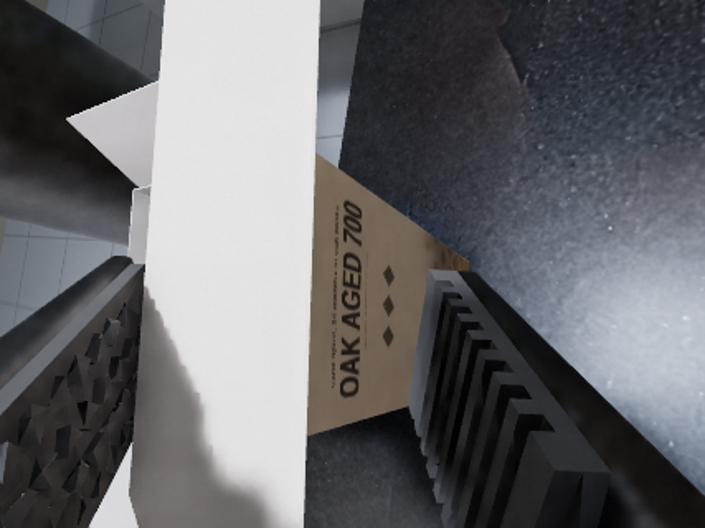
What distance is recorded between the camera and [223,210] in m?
0.06

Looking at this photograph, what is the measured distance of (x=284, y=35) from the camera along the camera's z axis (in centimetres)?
6.6

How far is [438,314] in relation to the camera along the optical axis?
0.204 feet

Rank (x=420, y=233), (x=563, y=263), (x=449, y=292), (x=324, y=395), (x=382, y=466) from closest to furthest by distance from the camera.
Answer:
(x=449, y=292) < (x=324, y=395) < (x=420, y=233) < (x=563, y=263) < (x=382, y=466)

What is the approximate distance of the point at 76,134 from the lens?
30.4 cm

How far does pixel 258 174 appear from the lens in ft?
0.20

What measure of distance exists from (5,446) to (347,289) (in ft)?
0.51

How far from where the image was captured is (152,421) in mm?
57

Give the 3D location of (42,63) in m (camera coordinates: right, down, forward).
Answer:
(-0.202, -0.129, 0.281)

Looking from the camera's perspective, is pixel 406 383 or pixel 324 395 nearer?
pixel 324 395

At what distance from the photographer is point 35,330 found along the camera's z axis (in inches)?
1.68

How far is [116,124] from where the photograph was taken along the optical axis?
16.3 cm

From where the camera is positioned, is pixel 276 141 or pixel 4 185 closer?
pixel 276 141

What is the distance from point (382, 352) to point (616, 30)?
31.9cm

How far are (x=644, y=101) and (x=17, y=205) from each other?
0.46 metres

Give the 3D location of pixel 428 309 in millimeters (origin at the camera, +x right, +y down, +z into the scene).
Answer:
(10, 7, 67)

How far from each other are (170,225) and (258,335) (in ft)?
0.07
